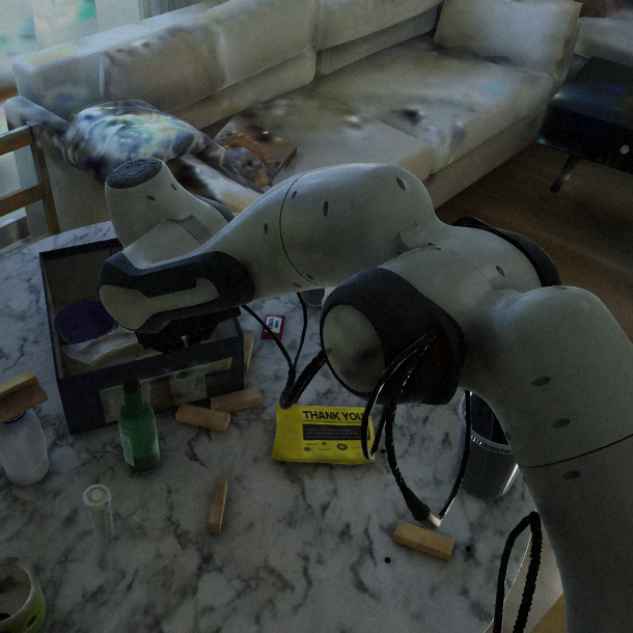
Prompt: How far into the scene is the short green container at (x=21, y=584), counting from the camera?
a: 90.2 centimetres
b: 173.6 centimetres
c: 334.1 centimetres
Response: a: 90.2 centimetres

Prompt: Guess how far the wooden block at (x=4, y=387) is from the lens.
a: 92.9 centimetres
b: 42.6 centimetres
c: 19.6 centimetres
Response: a: 92.9 centimetres

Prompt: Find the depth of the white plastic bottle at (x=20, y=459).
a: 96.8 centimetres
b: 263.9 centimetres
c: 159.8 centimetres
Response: a: 96.8 centimetres

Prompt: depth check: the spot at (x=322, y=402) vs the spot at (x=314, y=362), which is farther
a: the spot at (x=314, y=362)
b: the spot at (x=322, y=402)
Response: b: the spot at (x=322, y=402)

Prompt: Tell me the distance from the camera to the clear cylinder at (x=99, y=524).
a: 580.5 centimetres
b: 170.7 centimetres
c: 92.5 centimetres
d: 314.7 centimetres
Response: c: 92.5 centimetres

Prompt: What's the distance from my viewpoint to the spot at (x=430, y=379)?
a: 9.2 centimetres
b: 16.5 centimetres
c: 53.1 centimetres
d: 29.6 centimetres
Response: c: 53.1 centimetres

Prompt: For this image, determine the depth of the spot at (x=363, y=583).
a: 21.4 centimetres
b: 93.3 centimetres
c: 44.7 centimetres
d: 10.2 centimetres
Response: b: 93.3 centimetres

